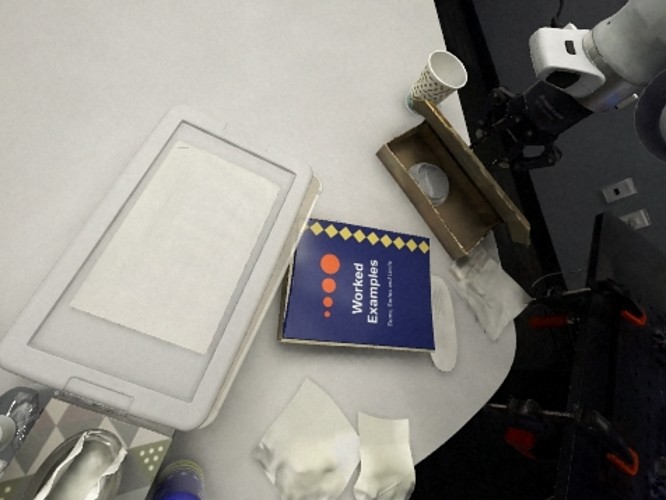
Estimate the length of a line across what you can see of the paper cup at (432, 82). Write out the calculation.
True size ≈ 7.3 cm
Endpoints: (421, 71), (447, 97)
Apparent size = √((447 − 421)² + (97 − 71)²) = 37 px
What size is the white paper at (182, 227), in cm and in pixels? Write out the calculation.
True size ≈ 21.5 cm
Endpoints: (137, 330), (215, 155)
Apparent size = √((215 − 137)² + (330 − 155)²) = 192 px
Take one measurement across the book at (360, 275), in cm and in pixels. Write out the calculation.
True size ≈ 18.5 cm
Endpoints: (355, 347), (364, 225)
Apparent size = √((364 − 355)² + (347 − 225)²) = 122 px
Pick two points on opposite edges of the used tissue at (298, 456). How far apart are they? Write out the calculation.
True size ≈ 12.9 cm
Endpoints: (266, 433), (343, 489)
Apparent size = √((343 − 266)² + (489 − 433)²) = 95 px
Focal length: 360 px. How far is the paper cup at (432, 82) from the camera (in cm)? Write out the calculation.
Depth = focal length × true size ÷ apparent size = 360 × 7.3 ÷ 37 = 71.0 cm
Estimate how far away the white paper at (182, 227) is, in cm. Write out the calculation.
Depth = focal length × true size ÷ apparent size = 360 × 21.5 ÷ 192 = 40.3 cm
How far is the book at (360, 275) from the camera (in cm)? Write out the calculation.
Depth = focal length × true size ÷ apparent size = 360 × 18.5 ÷ 122 = 54.6 cm
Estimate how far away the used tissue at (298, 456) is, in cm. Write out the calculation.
Depth = focal length × true size ÷ apparent size = 360 × 12.9 ÷ 95 = 48.9 cm
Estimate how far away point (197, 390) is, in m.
0.357
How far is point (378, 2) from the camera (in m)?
0.877
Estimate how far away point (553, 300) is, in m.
0.620
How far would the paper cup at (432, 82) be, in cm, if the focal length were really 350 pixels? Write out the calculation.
Depth = focal length × true size ÷ apparent size = 350 × 7.3 ÷ 37 = 69.1 cm
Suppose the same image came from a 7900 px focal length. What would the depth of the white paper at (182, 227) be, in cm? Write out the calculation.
Depth = focal length × true size ÷ apparent size = 7900 × 21.5 ÷ 192 = 884.6 cm
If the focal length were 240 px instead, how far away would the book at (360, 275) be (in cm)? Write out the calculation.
Depth = focal length × true size ÷ apparent size = 240 × 18.5 ÷ 122 = 36.4 cm
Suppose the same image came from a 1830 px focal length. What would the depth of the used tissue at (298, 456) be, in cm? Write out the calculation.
Depth = focal length × true size ÷ apparent size = 1830 × 12.9 ÷ 95 = 248.5 cm
